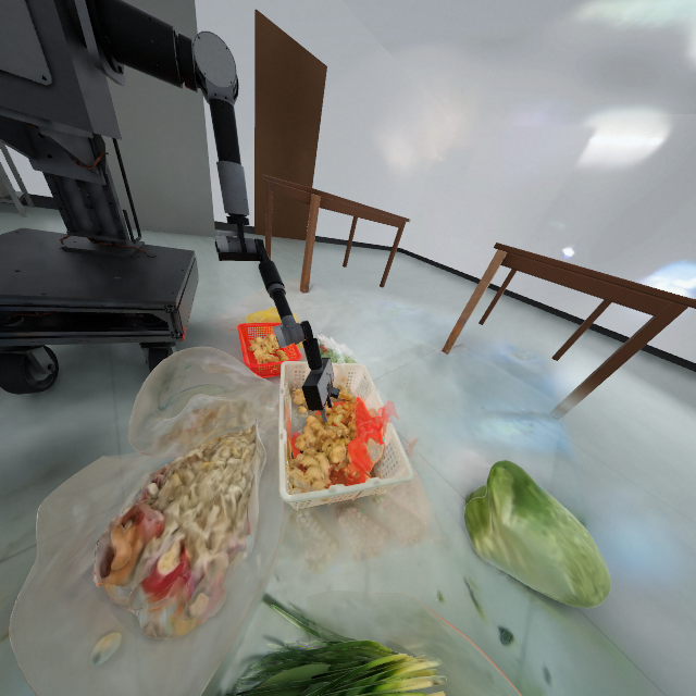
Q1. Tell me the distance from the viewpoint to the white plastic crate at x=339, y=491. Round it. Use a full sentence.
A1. The white plastic crate at x=339, y=491 has a depth from the camera of 20 inches.

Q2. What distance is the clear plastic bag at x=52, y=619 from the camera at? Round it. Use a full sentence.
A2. The clear plastic bag at x=52, y=619 appears at a camera distance of 14 inches.

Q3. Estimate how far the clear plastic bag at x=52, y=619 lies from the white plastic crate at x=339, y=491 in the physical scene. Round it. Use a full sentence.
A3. As the crow flies, the white plastic crate at x=339, y=491 to the clear plastic bag at x=52, y=619 is 20 inches.

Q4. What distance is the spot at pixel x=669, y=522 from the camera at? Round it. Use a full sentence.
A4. The distance from the camera to the spot at pixel x=669, y=522 comes out to 33 inches.

